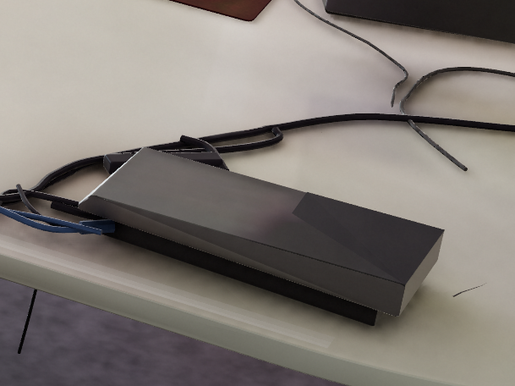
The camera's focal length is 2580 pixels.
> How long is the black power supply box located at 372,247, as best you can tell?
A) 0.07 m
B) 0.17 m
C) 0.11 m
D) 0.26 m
D) 0.26 m
